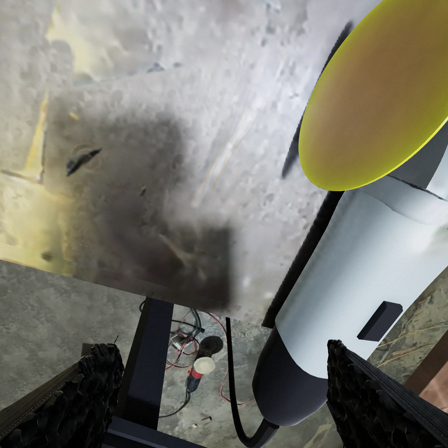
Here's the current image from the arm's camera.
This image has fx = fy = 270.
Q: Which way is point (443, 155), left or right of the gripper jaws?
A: right
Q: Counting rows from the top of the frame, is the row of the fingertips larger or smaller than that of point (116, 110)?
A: larger
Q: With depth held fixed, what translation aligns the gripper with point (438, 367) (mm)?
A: 212 right / 150 down
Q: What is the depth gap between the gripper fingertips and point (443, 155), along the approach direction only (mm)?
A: 62
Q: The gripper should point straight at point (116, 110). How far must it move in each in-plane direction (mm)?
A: 68 left / 84 up
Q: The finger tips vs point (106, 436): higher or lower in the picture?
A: higher
